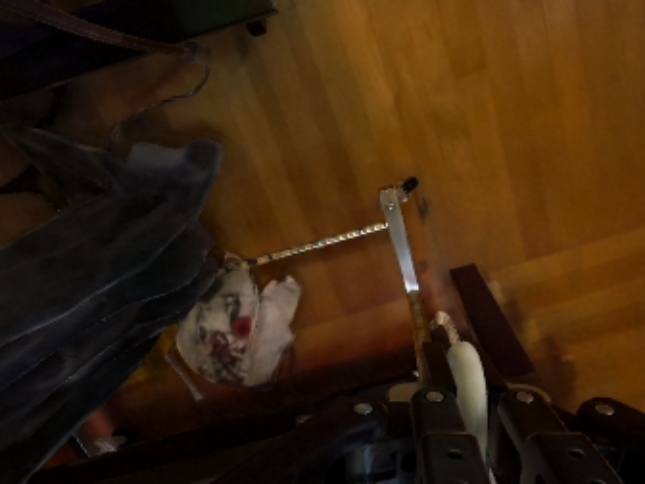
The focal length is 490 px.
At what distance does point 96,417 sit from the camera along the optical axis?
1.101 m

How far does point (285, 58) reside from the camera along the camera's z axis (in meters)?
0.863

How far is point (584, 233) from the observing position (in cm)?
87.7

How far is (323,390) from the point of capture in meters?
1.027

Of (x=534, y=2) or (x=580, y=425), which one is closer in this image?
(x=580, y=425)

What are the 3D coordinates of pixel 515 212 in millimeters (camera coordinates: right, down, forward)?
(359, -52, 882)

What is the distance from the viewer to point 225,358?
0.961 meters

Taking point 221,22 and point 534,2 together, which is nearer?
point 221,22

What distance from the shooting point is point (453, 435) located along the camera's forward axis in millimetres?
92

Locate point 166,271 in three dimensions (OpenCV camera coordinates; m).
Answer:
(-0.218, 0.049, 0.747)

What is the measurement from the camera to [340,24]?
33.06 inches

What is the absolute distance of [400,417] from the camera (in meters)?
0.117

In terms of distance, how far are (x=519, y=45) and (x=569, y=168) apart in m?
0.222

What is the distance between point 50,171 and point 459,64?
0.691 metres

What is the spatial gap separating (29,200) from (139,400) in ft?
1.433

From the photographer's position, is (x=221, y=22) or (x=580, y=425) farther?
(x=221, y=22)

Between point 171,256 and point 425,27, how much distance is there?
535 mm
